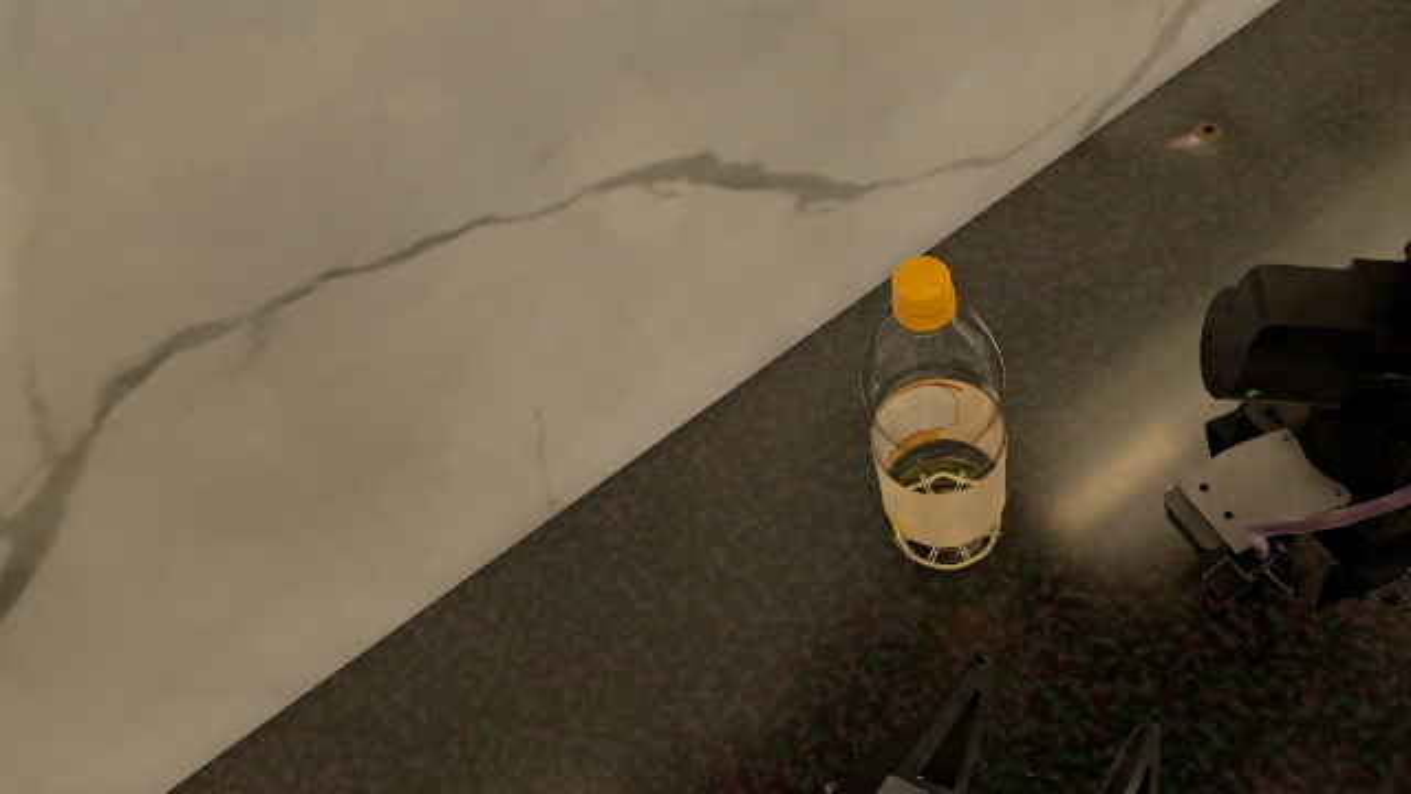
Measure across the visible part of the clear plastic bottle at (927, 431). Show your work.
Physical span ≈ 7.9 cm
Edge pixels: (870, 441), (1005, 419)
Apparent span = √((1005 − 870)² + (441 − 419)²) = 137 px
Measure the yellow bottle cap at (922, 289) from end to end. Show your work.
Physical span ≈ 3.1 cm
Edge pixels: (922, 255), (922, 315)
Apparent span = 315 − 255 = 60 px
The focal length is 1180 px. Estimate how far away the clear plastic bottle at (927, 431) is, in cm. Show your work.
Distance = focal length × physical span / apparent span = 1180 × 7.9 / 137 = 68.0 cm
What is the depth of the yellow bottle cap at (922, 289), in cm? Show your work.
Distance = focal length × physical span / apparent span = 1180 × 3.1 / 60 = 61.0 cm
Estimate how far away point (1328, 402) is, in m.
0.583
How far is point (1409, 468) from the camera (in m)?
0.649
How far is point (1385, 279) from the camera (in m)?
0.564
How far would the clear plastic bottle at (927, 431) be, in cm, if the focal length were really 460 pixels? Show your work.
Distance = focal length × physical span / apparent span = 460 × 7.9 / 137 = 26.5 cm
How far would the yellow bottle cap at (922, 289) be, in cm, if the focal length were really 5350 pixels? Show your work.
Distance = focal length × physical span / apparent span = 5350 × 3.1 / 60 = 276.4 cm
